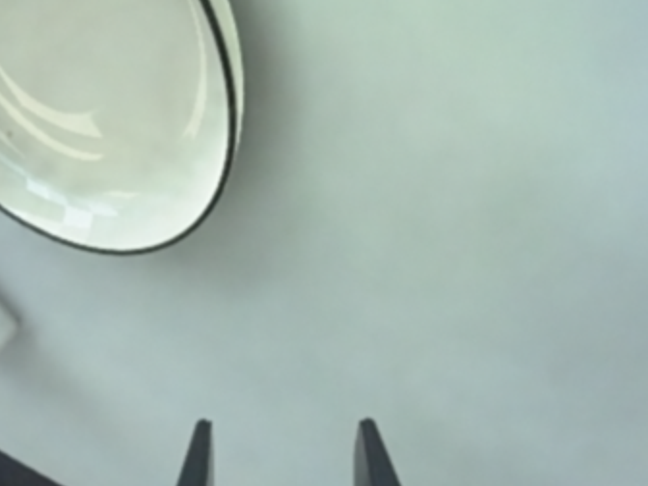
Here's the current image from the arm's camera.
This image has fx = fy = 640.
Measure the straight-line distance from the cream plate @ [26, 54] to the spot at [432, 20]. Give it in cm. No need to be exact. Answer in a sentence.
The straight-line distance between the cream plate @ [26, 54] and the spot at [432, 20] is 16 centimetres.

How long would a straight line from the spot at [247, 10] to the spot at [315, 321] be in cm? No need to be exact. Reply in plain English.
Straight-line distance, the spot at [247, 10] to the spot at [315, 321]: 15 centimetres.

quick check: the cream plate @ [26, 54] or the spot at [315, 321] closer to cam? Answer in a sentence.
Of the two, the cream plate @ [26, 54] and the spot at [315, 321], the one nearest the camera is the cream plate @ [26, 54].

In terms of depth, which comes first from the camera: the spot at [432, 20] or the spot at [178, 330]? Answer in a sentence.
For the spot at [432, 20] versus the spot at [178, 330], closer to the camera is the spot at [432, 20].

